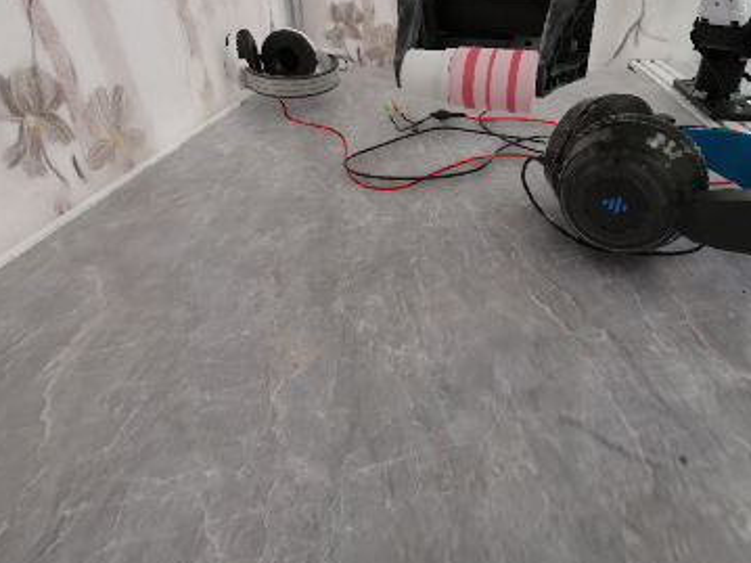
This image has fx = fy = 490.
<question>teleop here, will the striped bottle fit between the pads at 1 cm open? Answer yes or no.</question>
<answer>No</answer>
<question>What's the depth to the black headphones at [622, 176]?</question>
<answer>35.7 cm</answer>
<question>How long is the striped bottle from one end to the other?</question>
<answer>7.3 cm</answer>
